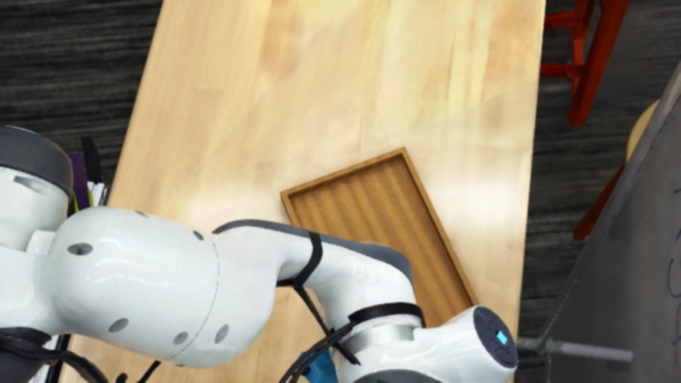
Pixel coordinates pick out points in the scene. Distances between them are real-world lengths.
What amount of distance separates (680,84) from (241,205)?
0.611m

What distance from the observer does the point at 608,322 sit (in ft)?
4.704

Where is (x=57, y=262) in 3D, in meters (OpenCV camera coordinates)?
(-0.207, 0.052, 0.722)

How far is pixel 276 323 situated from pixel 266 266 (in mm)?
505

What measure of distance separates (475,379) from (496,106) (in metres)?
0.595

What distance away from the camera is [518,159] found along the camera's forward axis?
4.645 feet

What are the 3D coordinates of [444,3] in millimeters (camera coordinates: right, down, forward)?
(161, -292, 1530)

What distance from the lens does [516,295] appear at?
1332 millimetres

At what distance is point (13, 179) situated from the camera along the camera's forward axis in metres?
0.752

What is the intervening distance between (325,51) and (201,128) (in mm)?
223

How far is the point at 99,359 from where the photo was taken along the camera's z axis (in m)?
1.308

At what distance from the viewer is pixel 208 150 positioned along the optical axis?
4.702 feet

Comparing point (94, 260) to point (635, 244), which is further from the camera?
point (635, 244)

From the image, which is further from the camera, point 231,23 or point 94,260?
point 231,23

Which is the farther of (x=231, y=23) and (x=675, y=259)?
(x=231, y=23)

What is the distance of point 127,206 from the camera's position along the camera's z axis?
1399mm

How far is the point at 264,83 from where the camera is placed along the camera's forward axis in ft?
4.848

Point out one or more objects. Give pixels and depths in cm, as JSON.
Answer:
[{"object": "wooden tray wall", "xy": [361, 168], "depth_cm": 139.1}]
